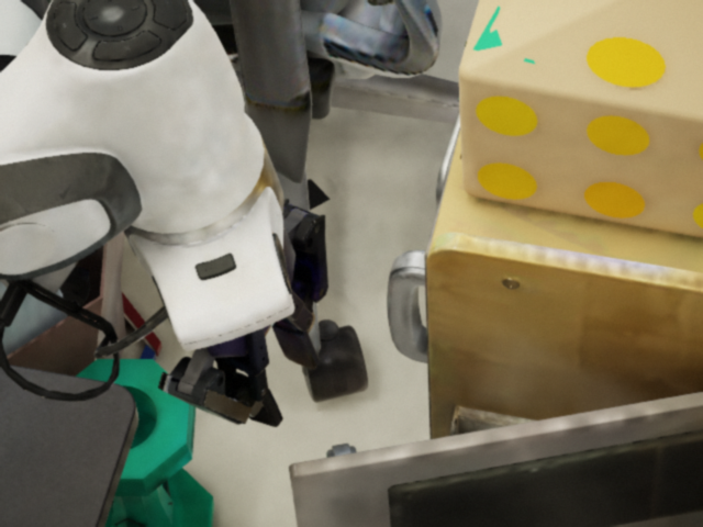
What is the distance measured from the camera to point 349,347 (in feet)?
8.576

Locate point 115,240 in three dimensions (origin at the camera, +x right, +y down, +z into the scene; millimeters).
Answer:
(-219, -21, 2529)

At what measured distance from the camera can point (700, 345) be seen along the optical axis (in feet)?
5.073

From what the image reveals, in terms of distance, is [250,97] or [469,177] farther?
[250,97]

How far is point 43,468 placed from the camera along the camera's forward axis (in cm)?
182.3

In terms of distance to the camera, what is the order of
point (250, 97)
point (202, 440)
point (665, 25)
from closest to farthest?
1. point (665, 25)
2. point (250, 97)
3. point (202, 440)

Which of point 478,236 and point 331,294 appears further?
point 331,294

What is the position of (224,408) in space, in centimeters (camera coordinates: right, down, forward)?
(-7.1, 8.2, 153.0)

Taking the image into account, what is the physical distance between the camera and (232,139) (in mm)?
1381

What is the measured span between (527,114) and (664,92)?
0.078m

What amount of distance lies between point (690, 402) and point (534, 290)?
10.8cm

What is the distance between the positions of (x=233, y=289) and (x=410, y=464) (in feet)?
0.575

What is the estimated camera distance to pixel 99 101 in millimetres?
1325

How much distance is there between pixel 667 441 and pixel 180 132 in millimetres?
369

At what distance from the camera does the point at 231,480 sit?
2.616 meters

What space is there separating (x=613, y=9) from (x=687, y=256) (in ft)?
0.550

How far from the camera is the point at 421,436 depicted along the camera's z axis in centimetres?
263.2

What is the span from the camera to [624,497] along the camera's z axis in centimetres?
159.5

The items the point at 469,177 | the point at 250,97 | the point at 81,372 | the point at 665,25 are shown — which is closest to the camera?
the point at 665,25

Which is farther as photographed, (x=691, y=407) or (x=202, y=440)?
(x=202, y=440)

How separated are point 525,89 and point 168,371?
1.271 metres

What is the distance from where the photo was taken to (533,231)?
1547mm

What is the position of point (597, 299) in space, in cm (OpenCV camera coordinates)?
(13.8, 2.0, 153.0)
